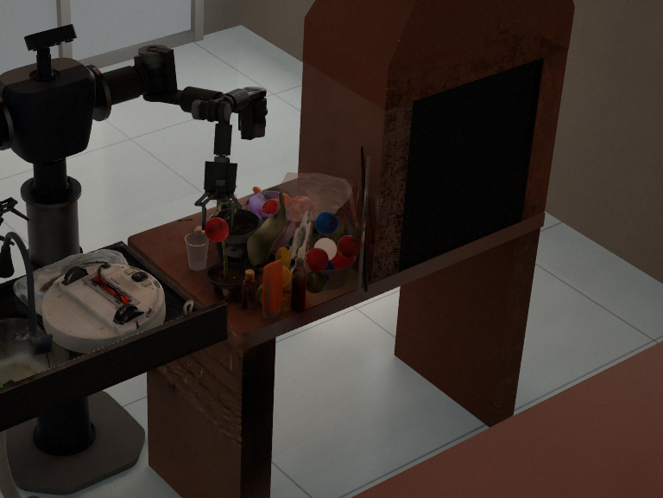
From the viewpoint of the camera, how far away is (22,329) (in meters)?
4.579

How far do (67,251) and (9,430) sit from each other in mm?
835

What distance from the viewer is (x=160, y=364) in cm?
440.0

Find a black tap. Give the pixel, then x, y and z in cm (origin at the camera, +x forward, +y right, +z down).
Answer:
(41, 339), at (408.4, -75.0, 23.3)

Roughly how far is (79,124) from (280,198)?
639mm

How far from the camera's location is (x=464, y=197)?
16.176ft

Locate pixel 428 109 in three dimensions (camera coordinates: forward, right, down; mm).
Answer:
(4631, 284, -408)

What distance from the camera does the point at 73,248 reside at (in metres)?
4.968

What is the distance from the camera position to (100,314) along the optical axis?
14.528 feet

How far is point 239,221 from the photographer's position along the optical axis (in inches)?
190.92

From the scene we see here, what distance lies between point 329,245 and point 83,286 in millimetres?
739

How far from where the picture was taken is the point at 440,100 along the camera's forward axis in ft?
15.403

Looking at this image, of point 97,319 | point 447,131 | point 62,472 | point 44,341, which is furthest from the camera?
point 62,472

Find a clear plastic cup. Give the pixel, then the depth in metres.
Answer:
[197, 240], 4.849 metres

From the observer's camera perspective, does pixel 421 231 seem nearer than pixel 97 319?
No

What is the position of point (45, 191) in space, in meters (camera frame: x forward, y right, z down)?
(4.844, -0.876, -0.176)

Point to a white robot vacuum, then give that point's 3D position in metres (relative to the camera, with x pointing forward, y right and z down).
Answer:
(82, 305), at (4.481, -0.706, 0.160)

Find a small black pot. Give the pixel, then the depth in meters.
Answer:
(225, 271), 4.707 meters

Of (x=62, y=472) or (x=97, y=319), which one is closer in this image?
(x=97, y=319)

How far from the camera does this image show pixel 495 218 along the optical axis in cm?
508.6

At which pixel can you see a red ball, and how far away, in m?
(216,226), 4.454 m

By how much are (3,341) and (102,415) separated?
3.311ft
